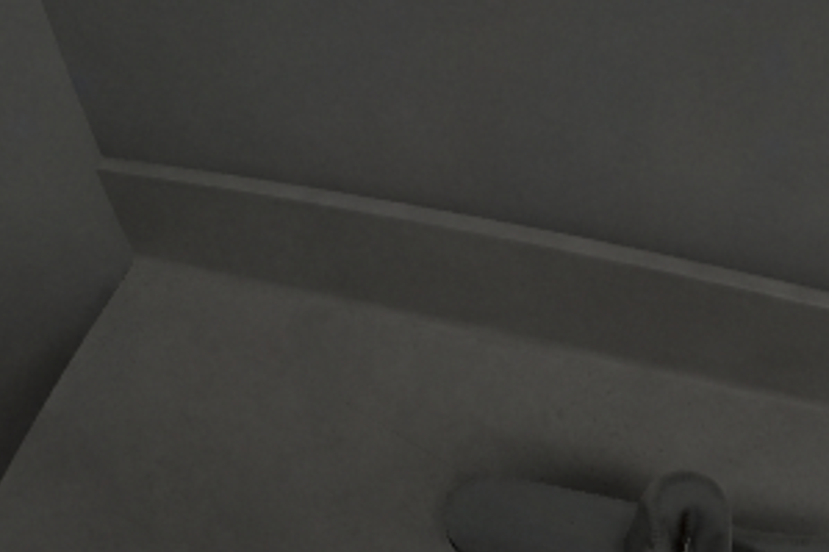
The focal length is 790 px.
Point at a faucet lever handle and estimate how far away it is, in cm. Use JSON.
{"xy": [686, 517], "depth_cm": 36.9}
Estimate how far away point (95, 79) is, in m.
0.466
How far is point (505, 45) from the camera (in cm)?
38.5
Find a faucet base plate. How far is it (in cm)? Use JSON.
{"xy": [539, 539], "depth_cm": 45.3}
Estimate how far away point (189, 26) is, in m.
0.416
